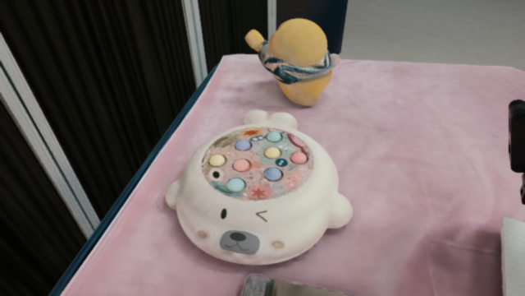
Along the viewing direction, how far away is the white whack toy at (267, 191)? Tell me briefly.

Roughly 35.6 cm.

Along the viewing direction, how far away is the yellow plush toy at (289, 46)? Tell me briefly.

Roughly 53.7 cm.

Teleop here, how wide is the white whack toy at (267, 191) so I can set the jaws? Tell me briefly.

Something like 20.3 cm.

